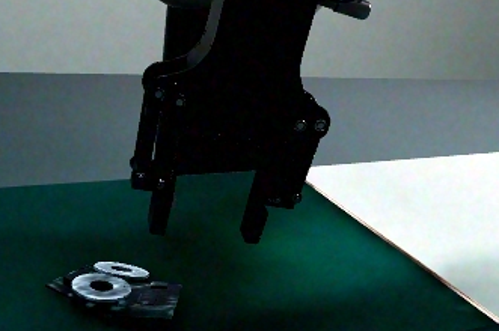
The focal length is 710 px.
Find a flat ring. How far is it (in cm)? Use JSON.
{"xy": [110, 267], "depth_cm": 44.9}
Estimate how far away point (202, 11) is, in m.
0.671
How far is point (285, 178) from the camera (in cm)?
36.1
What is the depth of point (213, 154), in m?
0.717
